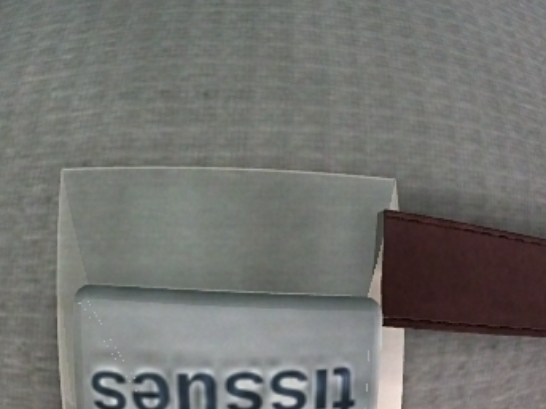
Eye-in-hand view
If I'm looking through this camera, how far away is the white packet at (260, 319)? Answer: 7.6 cm.
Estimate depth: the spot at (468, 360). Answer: 10.2 cm.
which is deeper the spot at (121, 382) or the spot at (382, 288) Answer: The spot at (382, 288).
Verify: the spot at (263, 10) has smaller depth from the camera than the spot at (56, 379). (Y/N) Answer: N.
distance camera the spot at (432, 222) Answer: 10.0 cm.
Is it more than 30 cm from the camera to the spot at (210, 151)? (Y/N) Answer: N.
